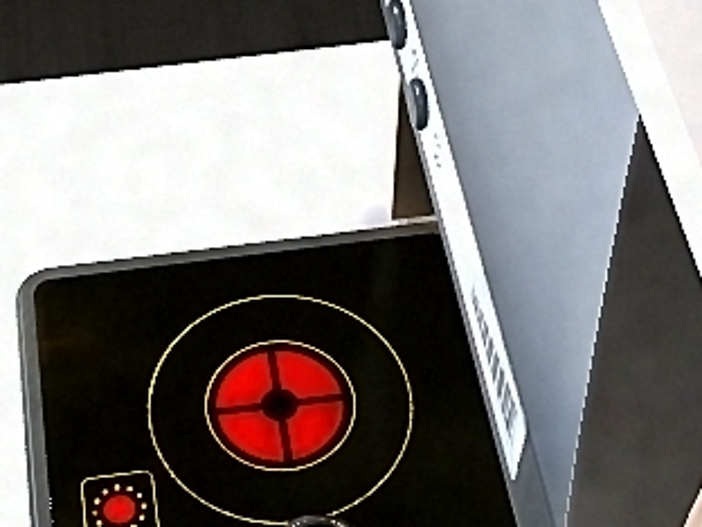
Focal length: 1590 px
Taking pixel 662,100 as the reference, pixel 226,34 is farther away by 131.1cm.
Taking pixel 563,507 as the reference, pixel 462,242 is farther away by 5.2cm.
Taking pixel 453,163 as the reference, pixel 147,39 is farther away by 116.4cm.
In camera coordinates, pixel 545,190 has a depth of 33.9cm.
